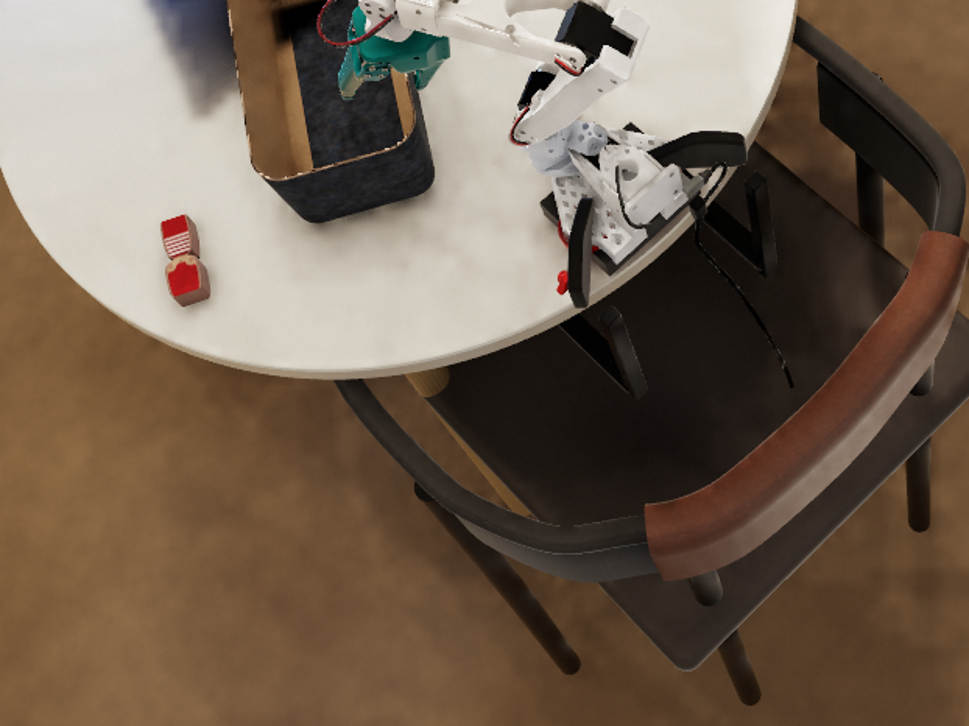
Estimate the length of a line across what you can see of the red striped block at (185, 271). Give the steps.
True span ≈ 7.5 cm
Edge pixels: (172, 218), (193, 303)
Span in the image = √((193 - 172)² + (303 - 218)²) = 88 px
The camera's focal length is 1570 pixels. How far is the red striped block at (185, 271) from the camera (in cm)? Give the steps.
Depth = focal length · true span / span in the image = 1570 · 7.5 / 88 = 133.8 cm
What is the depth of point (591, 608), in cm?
185.5
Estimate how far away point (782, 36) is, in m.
1.29
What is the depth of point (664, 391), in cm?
147.4
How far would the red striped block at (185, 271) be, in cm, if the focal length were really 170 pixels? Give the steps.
Depth = focal length · true span / span in the image = 170 · 7.5 / 88 = 14.5 cm
